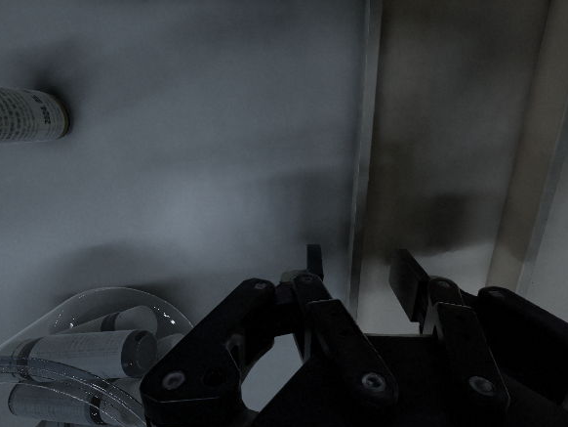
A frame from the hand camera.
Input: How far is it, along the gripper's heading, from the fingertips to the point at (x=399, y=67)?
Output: about 1.6 cm
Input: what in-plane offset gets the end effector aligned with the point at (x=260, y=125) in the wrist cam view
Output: left by 5.1 cm; up by 7.1 cm
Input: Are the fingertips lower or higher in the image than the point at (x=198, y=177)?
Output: lower
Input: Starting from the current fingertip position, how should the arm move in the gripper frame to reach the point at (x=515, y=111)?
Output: right by 8.1 cm; up by 7.7 cm; forward by 1.5 cm
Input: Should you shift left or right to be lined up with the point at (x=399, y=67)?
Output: right
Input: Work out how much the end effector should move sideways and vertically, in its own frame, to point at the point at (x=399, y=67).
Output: right by 1.9 cm; up by 9.7 cm
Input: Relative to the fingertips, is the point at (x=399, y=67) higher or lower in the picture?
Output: higher
